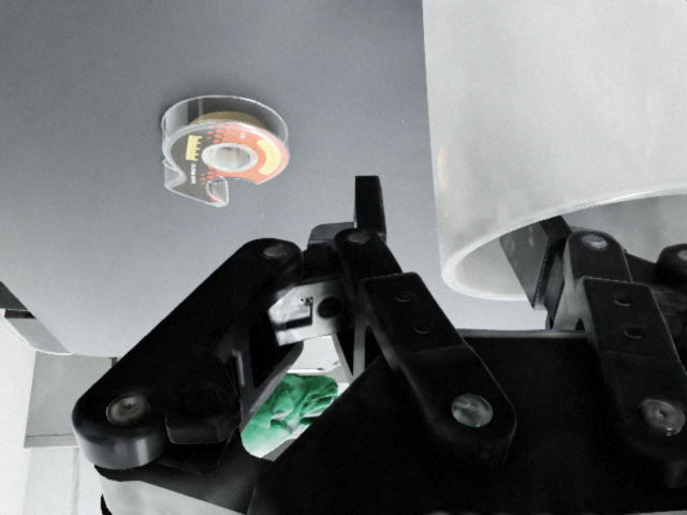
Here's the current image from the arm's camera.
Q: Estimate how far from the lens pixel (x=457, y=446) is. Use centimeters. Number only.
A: 7.0
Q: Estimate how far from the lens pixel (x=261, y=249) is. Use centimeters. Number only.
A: 11.8
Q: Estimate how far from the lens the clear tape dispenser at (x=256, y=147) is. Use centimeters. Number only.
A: 29.5
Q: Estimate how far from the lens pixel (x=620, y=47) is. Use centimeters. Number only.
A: 12.9
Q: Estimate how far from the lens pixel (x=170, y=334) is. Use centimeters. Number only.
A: 9.3
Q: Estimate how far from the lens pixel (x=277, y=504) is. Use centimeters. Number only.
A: 6.9
